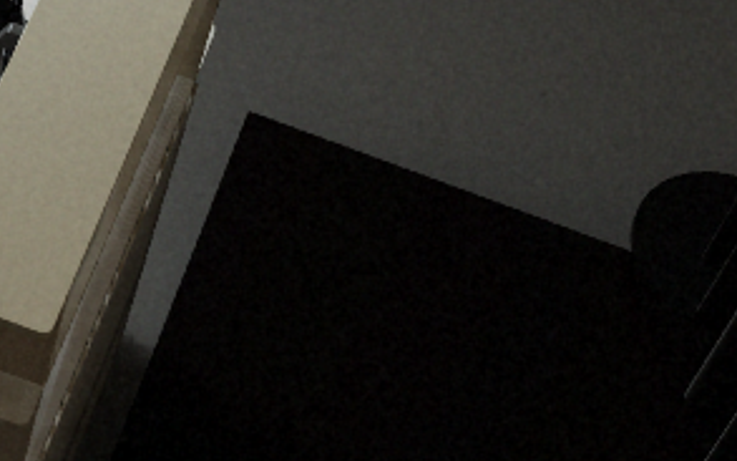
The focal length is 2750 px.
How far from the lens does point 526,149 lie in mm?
3580

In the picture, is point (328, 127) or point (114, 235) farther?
point (328, 127)

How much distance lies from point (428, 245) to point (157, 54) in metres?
1.219

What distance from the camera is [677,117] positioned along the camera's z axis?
367.9 cm

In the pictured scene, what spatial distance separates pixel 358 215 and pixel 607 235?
1.081ft

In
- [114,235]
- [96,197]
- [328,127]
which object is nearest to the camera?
[96,197]

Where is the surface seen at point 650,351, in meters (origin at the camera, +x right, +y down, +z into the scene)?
(0.348, 0.149, 3.422)

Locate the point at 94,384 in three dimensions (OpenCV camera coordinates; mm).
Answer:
(-290, 162, 2899)

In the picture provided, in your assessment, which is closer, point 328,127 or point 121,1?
point 121,1

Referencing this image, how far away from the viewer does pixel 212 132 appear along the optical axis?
347.0 centimetres

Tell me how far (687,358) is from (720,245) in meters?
0.159

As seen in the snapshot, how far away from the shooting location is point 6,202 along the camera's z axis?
212.6cm

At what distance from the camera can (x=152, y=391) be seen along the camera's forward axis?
3.205 meters

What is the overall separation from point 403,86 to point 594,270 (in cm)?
35.6

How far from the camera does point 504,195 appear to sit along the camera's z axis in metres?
3.524

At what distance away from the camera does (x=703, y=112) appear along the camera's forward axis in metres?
3.696

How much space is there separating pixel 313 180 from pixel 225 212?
132 mm

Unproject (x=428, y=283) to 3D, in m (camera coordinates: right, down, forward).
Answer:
(0.074, 0.065, 3.401)

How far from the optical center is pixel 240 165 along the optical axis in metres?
3.441

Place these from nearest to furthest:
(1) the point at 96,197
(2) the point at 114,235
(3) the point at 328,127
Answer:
(1) the point at 96,197 < (2) the point at 114,235 < (3) the point at 328,127

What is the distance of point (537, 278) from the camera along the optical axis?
3448mm

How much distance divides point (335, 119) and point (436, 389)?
420 millimetres
